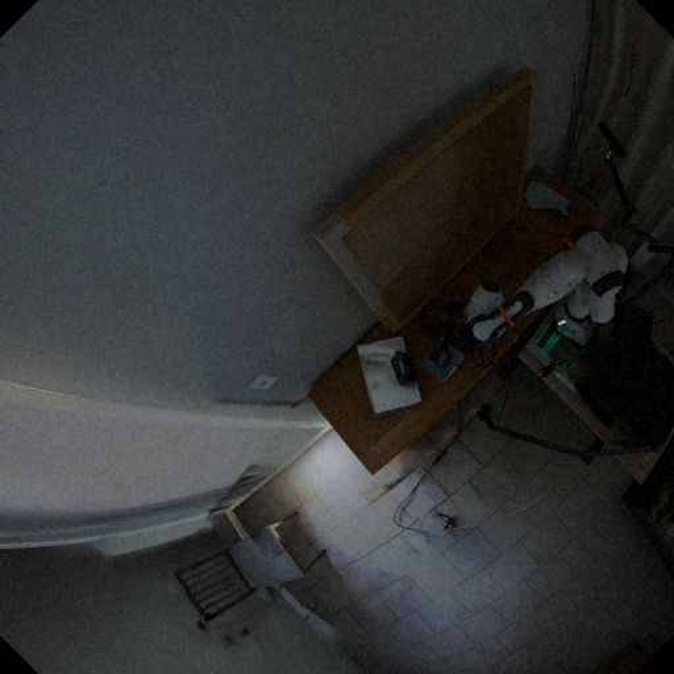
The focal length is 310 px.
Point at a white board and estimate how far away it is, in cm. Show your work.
Location: (395, 367)
Opposite edges: (382, 341), (398, 410)
Apparent size = √((398 - 382)² + (410 - 341)²) = 71 px
Actual size ≈ 31.4 cm
Distance from the camera = focal length · actual size / apparent size = 310 · 31.4 / 71 = 137.1 cm
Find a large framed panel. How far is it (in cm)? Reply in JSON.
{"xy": [464, 194], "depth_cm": 86.1}
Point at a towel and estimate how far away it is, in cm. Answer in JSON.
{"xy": [541, 194], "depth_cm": 125.2}
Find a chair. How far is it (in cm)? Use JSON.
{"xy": [269, 560], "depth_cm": 166.5}
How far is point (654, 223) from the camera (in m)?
1.091
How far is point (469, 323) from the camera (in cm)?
104.2
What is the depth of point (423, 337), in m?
1.320
